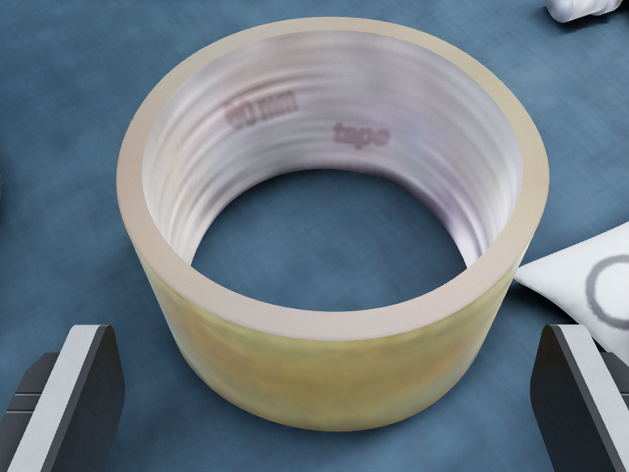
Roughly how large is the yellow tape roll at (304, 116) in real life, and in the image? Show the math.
Physical size ~ 9.8 cm
Edge pixels: (228, 401), (403, 25)
Apparent size = sqrt((403 - 228)**2 + (401 - 25)**2) = 415 px
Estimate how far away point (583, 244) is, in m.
0.185
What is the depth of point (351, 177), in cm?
21.4
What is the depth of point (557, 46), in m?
0.245
